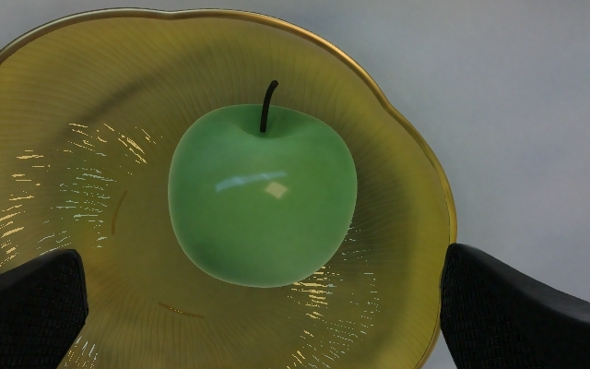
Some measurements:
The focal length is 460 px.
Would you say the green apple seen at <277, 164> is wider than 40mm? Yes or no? yes
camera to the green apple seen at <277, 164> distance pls Around 155mm.
